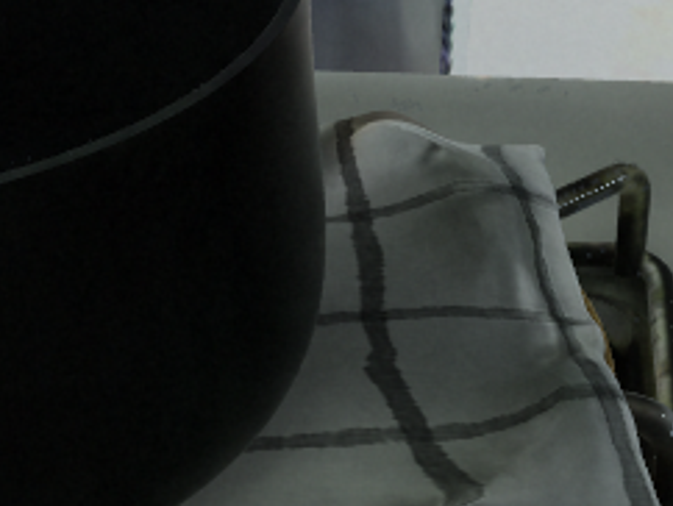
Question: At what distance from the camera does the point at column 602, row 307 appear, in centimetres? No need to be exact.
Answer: Around 58cm

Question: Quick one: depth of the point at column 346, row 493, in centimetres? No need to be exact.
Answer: Around 41cm

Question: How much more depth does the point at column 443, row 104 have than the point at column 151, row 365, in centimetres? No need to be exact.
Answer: Around 25cm

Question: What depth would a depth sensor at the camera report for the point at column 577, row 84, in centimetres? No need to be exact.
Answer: Around 63cm

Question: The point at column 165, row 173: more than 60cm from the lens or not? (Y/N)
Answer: N

